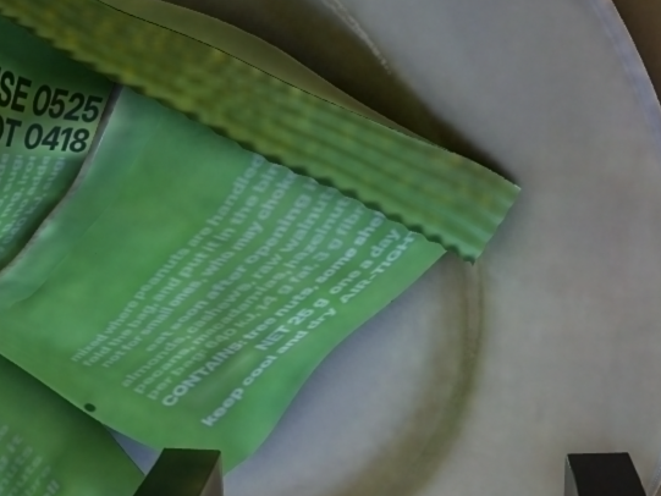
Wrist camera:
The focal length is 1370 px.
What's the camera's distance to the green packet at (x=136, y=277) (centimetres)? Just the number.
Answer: 19.9
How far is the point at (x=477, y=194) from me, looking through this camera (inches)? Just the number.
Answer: 7.6
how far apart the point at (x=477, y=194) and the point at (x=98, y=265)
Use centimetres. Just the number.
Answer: 5.5
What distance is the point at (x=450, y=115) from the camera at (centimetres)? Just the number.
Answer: 19.4
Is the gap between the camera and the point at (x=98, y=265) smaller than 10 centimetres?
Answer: no
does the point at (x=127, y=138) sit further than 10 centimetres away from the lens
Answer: yes
